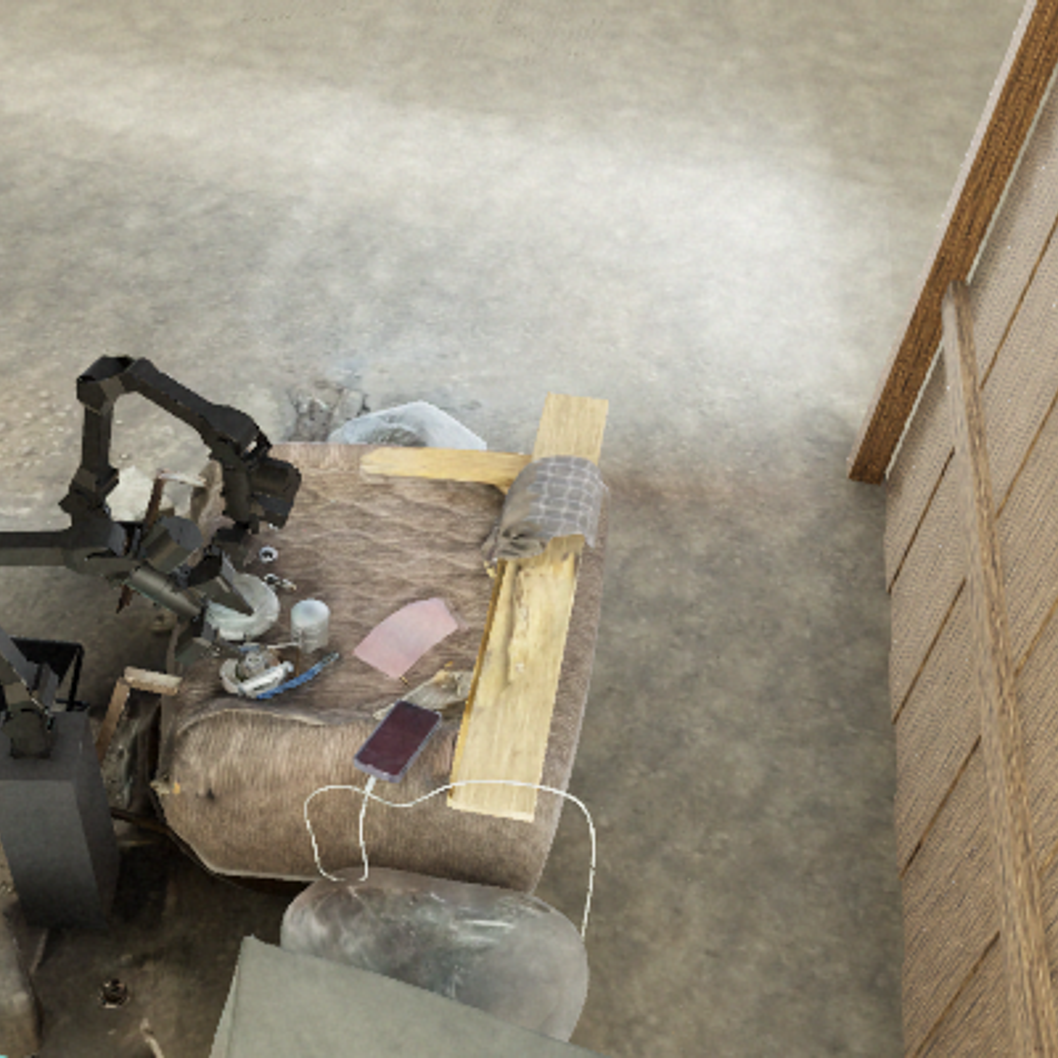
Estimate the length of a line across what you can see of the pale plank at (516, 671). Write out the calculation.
Actual span ≈ 11.7 cm
Endpoints: (484, 665), (557, 679)
Span in pixels = √((557 − 484)² + (679 − 665)²) = 74 px
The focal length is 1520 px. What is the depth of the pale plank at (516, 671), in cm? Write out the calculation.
Distance = focal length × actual span ÷ span in pixels = 1520 × 11.7 ÷ 74 = 240.3 cm
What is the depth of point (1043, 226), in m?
2.81
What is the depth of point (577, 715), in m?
2.44
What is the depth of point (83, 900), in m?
2.57
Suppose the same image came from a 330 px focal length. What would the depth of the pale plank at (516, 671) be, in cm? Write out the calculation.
Distance = focal length × actual span ÷ span in pixels = 330 × 11.7 ÷ 74 = 52.2 cm
